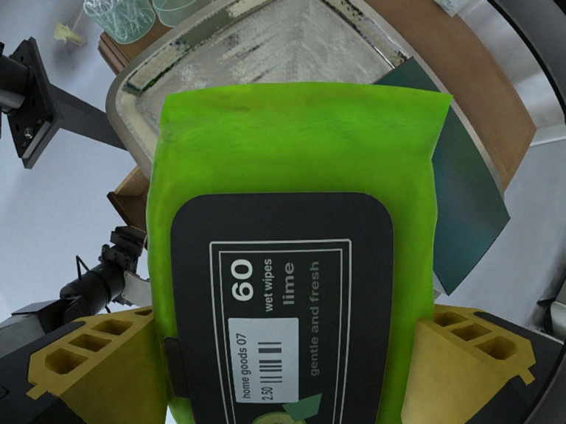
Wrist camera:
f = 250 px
Compute the depth of the pale yellow scoop at column 61, row 31 in camera coordinates.
609 millimeters
Say the depth of the bright green wipes packet at column 307, row 269.
63 millimeters
Quick one: depth of pixel column 406, row 376?
65 millimeters
Which of pixel column 517, row 326 and pixel column 397, row 6 is at the front, depth-wise?
Pixel column 517, row 326
What distance is pixel column 309, row 324 from the camera at?
63 millimeters
Give me the range from the camera to pixel column 202, row 163.
69 millimeters
